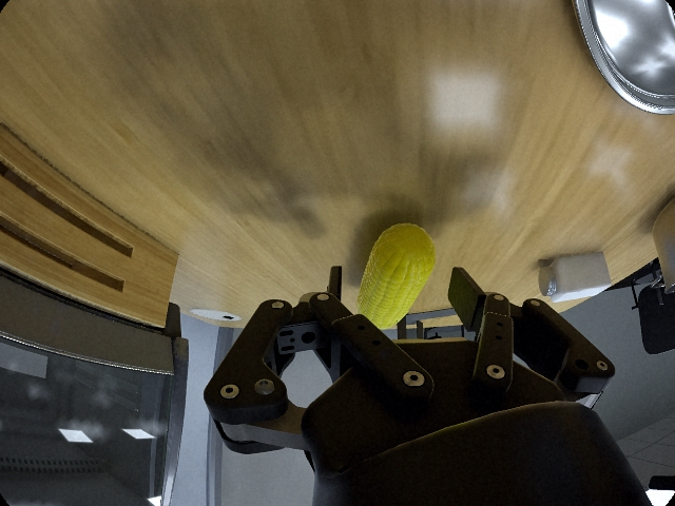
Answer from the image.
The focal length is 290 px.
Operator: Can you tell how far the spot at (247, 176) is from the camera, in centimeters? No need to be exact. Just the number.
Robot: 13
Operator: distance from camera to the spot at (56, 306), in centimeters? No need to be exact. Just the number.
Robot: 10
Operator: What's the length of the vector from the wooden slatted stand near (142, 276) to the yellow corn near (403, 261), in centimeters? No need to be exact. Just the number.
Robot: 18
